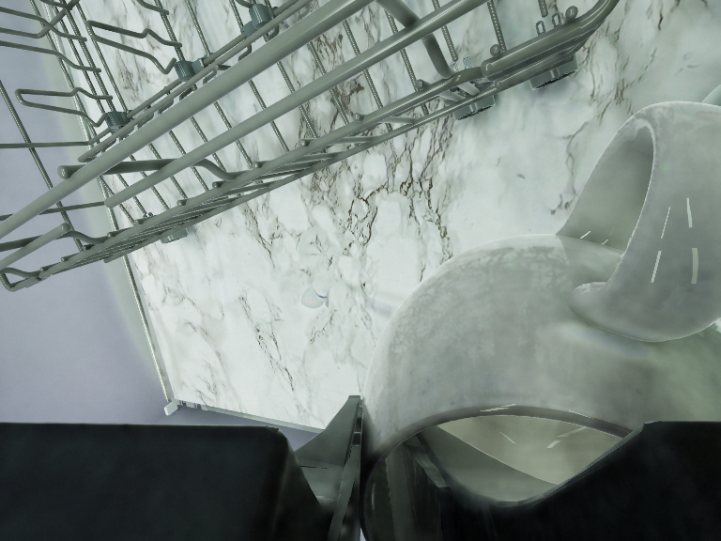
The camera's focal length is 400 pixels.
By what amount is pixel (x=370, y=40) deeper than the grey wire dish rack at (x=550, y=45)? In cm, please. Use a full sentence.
From the camera, pixel (x=370, y=40) is more distant than the grey wire dish rack at (x=550, y=45) by 17.4 centimeters.
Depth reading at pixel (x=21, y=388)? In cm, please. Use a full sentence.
From the lens, pixel (x=21, y=388) is about 44.3 centimeters away.
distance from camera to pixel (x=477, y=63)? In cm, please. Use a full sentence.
The depth at pixel (x=477, y=63) is 28.9 centimeters.
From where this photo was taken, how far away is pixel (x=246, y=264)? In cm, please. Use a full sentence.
As far as I can tell, pixel (x=246, y=264) is 43.7 centimeters from the camera.
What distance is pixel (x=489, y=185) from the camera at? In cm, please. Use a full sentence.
The distance between the camera and pixel (x=489, y=185) comes out to 31.2 centimeters.
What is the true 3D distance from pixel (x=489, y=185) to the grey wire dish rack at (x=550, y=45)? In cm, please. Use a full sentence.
The Euclidean distance from pixel (x=489, y=185) to the grey wire dish rack at (x=550, y=45) measures 17.6 centimeters.
